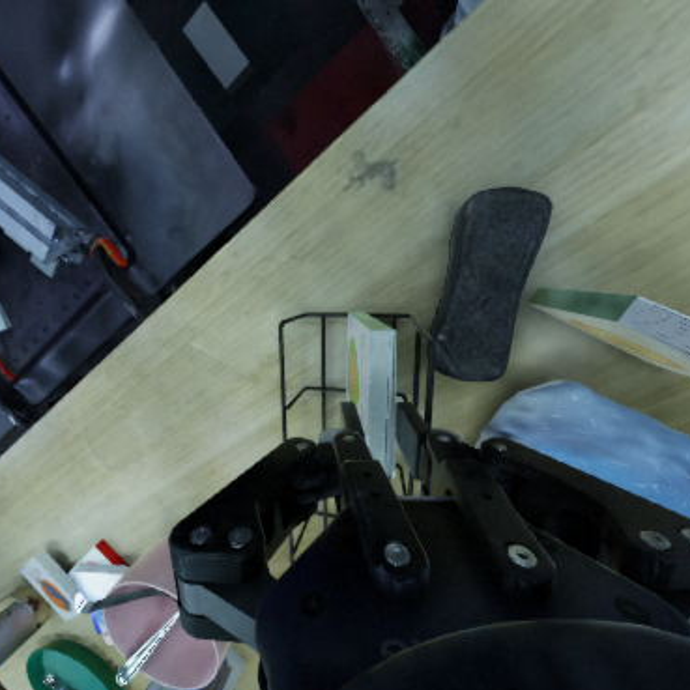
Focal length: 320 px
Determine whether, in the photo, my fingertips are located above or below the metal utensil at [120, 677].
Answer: above
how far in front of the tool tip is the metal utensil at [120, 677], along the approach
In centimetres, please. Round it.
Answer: 6
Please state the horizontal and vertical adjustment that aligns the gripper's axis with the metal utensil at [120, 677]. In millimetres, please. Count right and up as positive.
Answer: (-221, -304)
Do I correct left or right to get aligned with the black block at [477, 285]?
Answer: right
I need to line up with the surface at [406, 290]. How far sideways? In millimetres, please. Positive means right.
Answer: 39
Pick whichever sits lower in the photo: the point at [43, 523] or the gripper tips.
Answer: the point at [43, 523]
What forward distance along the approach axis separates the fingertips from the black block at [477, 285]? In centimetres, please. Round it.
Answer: 6
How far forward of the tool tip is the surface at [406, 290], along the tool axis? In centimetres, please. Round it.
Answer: 10
